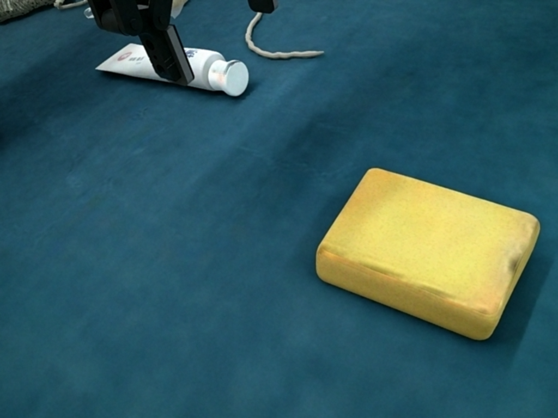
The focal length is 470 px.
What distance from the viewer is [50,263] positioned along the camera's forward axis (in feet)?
1.071

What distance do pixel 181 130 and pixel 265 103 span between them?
2.99 inches

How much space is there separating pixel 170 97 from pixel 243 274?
229 millimetres

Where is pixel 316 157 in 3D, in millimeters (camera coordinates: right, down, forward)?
(27, -38, 343)

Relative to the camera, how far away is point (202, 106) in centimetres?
41.9

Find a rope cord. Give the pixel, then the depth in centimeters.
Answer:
(250,45), 46.5 centimeters

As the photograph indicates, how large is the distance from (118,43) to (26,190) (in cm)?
23.9

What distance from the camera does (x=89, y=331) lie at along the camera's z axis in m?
0.281

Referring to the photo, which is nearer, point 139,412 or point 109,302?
point 139,412

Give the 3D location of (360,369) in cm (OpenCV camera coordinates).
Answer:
(4.1, 8.0, 23.2)

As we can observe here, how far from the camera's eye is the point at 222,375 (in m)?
0.245

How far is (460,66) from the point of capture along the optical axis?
38.0 cm

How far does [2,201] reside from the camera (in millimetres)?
386

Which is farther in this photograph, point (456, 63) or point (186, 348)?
point (456, 63)

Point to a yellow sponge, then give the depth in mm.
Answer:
(407, 262), 233 mm

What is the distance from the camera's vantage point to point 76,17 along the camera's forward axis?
0.626 metres

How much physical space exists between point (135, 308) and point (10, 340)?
0.082 meters

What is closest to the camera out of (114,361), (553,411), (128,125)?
(553,411)

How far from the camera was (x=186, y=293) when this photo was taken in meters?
0.285
